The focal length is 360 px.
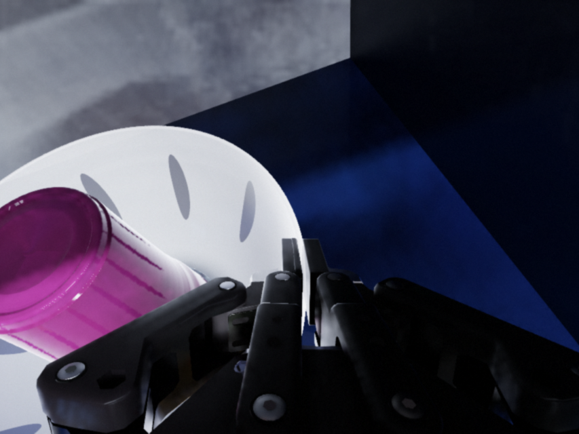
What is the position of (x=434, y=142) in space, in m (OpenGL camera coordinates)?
(0.105, 0.054, -0.265)

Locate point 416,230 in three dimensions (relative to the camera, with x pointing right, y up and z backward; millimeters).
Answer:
(87, -9, -249)

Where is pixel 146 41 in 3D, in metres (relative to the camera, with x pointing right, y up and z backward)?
(-0.114, 0.140, -0.278)

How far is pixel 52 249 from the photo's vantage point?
0.419 ft

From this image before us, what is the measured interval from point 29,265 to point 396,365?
5.02 inches

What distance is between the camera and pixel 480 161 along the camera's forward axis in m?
0.223

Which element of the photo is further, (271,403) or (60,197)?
(60,197)

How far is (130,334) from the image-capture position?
8.8 cm

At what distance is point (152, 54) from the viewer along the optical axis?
11.33 inches

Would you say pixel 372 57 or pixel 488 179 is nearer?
pixel 488 179

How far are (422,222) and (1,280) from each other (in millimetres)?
234

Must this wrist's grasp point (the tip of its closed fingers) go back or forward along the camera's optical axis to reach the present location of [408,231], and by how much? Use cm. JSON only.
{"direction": "forward", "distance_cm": 8.4}

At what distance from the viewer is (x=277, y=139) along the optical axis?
12.30 inches

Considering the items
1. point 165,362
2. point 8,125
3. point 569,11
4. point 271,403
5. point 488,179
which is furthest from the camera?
point 8,125

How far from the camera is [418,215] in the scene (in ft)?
0.836

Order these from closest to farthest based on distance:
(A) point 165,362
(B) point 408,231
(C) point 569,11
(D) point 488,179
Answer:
(A) point 165,362
(C) point 569,11
(D) point 488,179
(B) point 408,231

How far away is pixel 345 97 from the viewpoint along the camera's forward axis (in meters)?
0.328

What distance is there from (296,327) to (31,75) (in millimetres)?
304

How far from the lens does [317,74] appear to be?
351 mm

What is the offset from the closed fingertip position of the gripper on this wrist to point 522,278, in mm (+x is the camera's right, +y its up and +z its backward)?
(137, -18, -57)

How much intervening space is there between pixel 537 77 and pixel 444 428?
160mm

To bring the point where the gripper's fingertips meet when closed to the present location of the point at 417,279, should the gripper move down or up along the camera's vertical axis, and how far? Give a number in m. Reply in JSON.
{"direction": "down", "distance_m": 0.020}

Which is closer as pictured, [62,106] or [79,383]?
[79,383]

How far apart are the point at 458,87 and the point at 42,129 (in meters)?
0.330

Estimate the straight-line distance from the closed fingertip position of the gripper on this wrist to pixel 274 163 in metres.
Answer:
0.149

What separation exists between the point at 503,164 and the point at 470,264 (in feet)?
0.215

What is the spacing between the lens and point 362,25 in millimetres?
307
